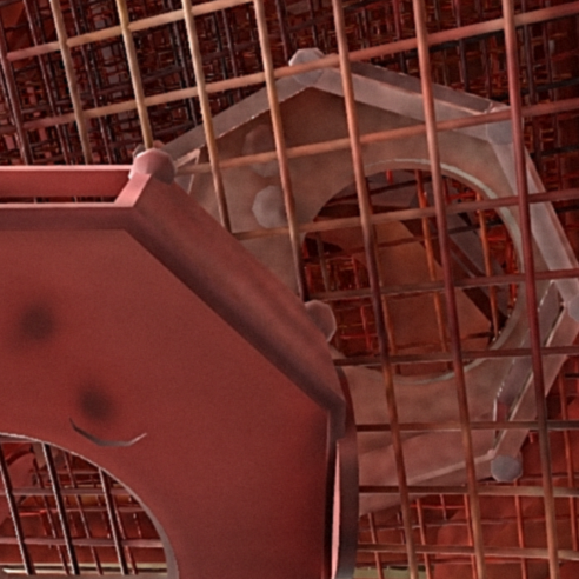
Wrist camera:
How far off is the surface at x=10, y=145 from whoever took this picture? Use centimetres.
81.6 centimeters.
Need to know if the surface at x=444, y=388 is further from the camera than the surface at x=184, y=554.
Yes.
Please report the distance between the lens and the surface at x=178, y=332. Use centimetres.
11.7 centimeters.
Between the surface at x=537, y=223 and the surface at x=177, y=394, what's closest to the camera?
The surface at x=177, y=394.
